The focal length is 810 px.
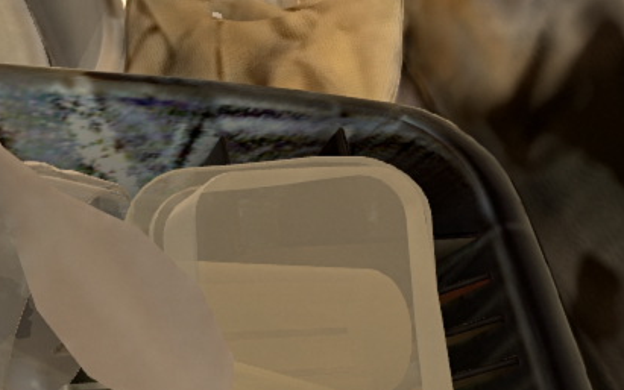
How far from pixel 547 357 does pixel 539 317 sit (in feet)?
0.05

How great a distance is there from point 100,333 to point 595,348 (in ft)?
0.94

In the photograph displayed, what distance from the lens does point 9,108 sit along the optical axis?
0.880 feet

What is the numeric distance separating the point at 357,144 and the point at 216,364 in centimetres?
19.1

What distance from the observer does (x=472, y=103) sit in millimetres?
398

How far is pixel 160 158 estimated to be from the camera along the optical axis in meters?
0.32

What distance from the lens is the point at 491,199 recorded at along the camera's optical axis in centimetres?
31.5

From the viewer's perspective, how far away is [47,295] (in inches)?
5.57

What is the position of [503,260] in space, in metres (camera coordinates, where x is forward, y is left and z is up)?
(0.304, -0.071, -0.024)

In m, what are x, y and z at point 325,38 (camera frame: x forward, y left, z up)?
(0.392, -0.006, 0.075)

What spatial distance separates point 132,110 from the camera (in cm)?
28.4

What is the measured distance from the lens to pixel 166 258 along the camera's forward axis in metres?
0.14

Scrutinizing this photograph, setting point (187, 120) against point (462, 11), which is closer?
point (187, 120)

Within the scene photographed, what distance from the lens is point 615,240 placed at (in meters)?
0.35

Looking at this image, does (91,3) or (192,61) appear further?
(91,3)

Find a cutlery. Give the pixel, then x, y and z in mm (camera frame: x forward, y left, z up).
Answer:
[99,272], at (144, 38, -14)

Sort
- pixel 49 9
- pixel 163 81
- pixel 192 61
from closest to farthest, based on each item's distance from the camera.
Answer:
pixel 163 81 → pixel 192 61 → pixel 49 9

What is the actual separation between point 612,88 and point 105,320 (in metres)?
0.26
